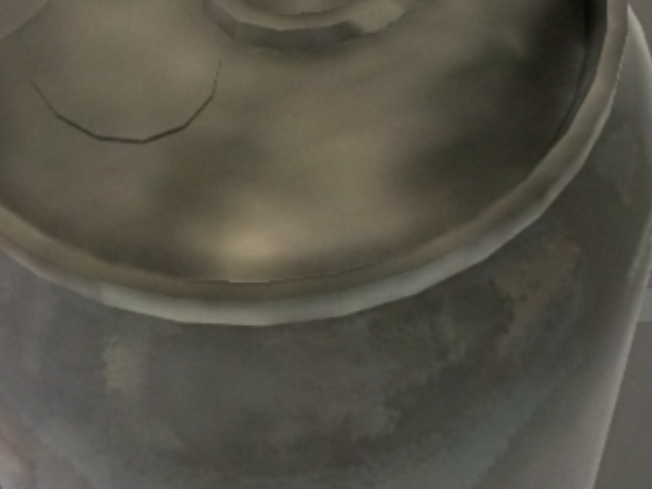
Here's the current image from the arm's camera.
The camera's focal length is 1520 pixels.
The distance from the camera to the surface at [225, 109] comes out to 11.0 centimetres.
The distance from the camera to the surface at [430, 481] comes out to 11.4 centimetres.
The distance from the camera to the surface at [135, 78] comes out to 11.1 centimetres.
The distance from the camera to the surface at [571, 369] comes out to 11.5 centimetres.
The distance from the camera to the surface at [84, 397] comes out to 10.9 centimetres.
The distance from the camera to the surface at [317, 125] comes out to 10.9 centimetres.
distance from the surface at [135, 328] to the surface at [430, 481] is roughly 2.6 centimetres
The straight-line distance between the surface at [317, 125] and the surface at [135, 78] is 1.4 centimetres.
